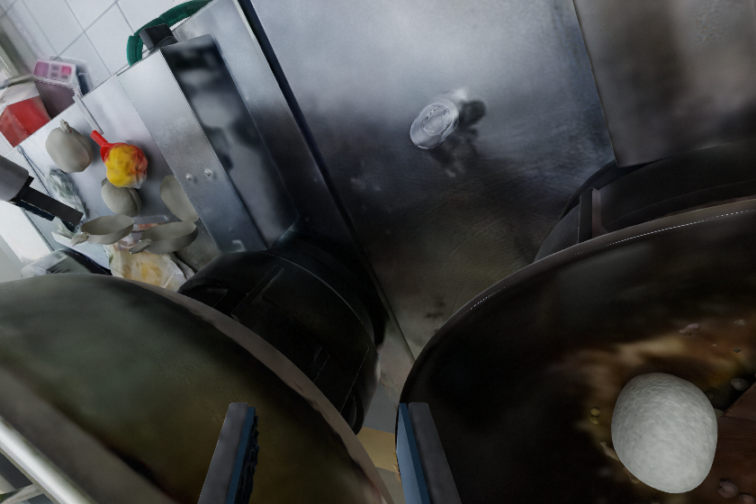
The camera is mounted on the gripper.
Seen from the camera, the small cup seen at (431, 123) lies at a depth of 368 mm.
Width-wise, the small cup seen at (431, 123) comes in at 31 mm.
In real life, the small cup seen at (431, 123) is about 50 mm long.
